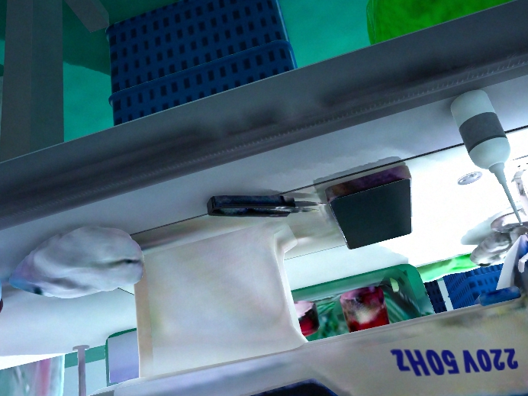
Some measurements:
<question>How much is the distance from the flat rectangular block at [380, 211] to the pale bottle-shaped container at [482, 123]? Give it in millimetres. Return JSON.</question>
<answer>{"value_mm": 159}</answer>
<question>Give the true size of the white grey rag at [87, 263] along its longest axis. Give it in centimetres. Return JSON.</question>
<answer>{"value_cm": 12.1}</answer>
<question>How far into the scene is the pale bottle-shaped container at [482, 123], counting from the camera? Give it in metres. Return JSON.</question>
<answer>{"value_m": 0.310}</answer>
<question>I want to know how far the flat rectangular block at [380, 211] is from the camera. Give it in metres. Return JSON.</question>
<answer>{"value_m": 0.456}</answer>
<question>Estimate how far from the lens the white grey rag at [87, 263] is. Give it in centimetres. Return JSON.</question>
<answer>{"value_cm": 40.6}</answer>
